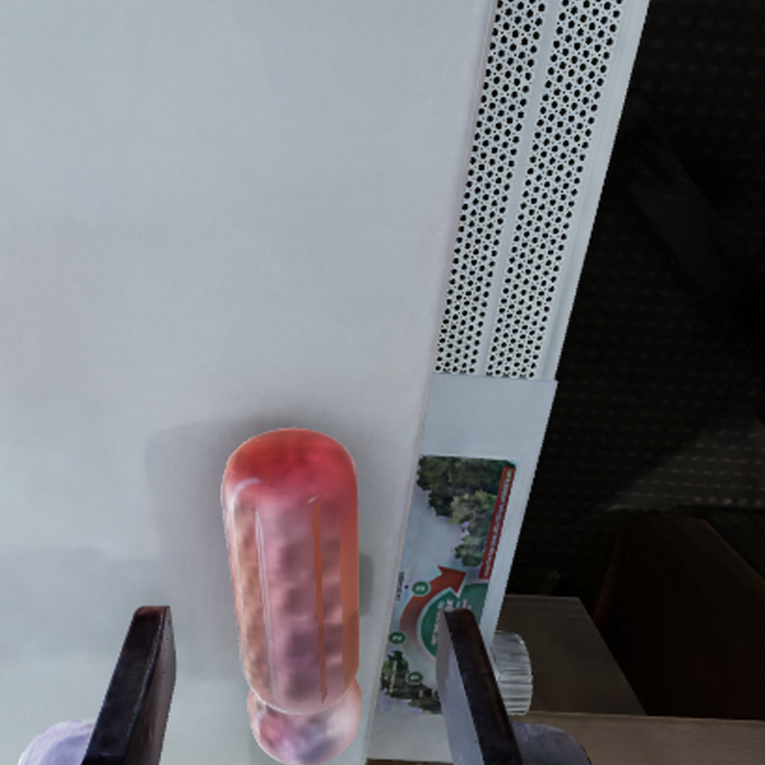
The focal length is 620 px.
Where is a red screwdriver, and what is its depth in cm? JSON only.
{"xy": [281, 511], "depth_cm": 11.5}
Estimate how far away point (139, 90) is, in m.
0.11
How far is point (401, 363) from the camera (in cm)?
13.4
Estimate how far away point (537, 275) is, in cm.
30.4
